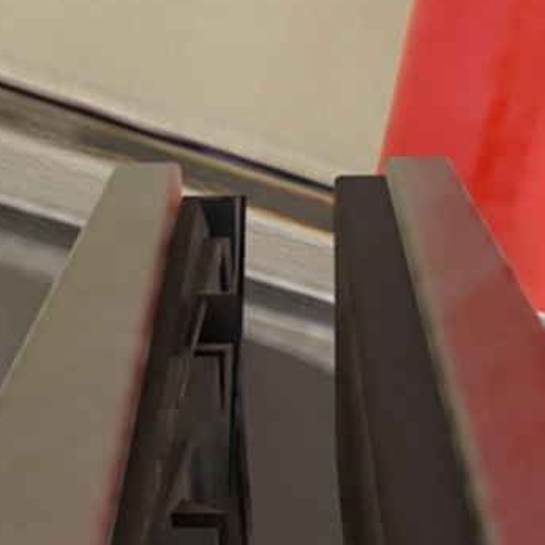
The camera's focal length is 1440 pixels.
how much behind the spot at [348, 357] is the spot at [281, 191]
6.9 inches
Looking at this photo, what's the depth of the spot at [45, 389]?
2.2 inches
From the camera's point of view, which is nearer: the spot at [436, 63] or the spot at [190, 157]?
The spot at [436, 63]
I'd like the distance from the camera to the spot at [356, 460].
2.5 inches
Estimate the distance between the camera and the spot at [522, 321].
2.4 inches
